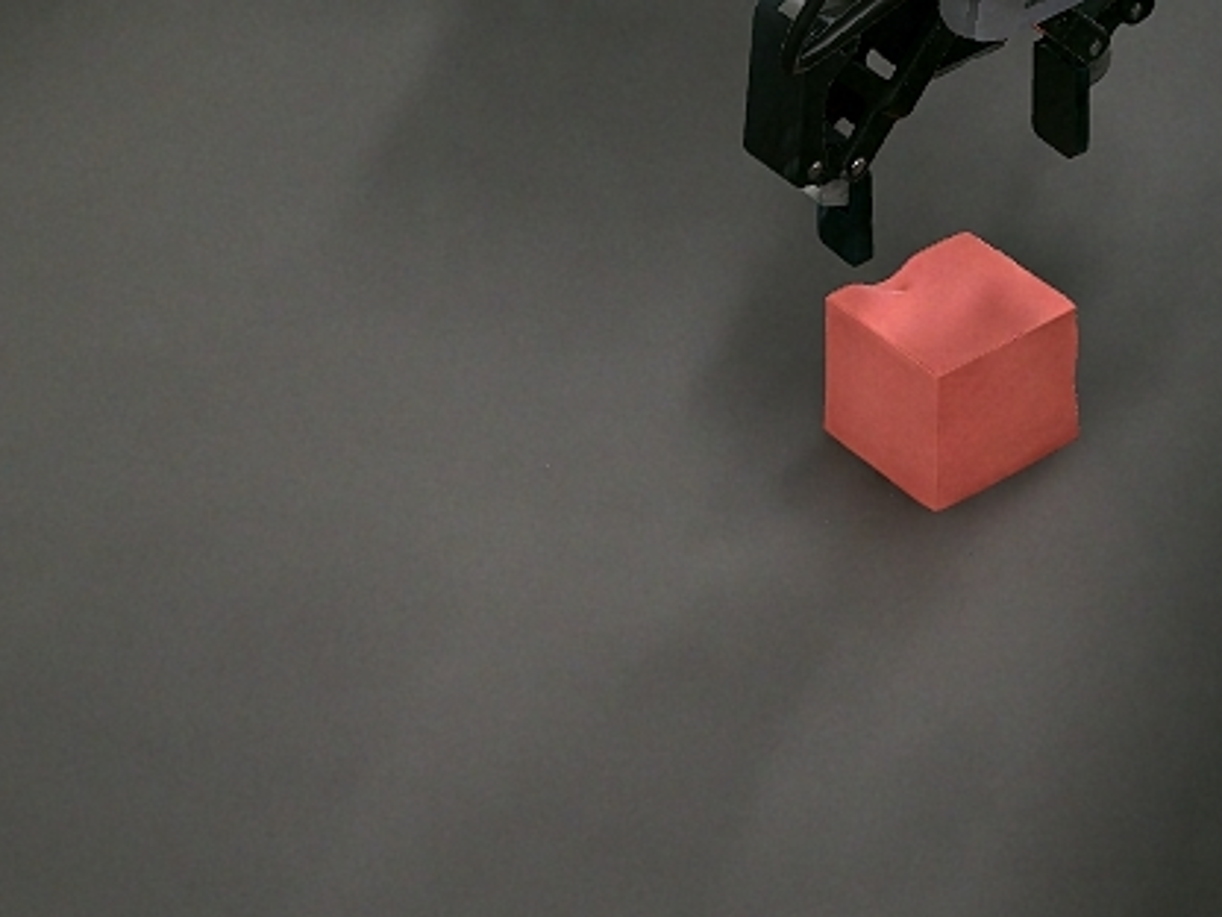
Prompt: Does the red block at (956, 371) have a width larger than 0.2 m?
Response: no

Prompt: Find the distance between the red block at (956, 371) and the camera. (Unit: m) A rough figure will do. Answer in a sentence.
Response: The range from the camera to the red block at (956, 371) is 1.7 m.

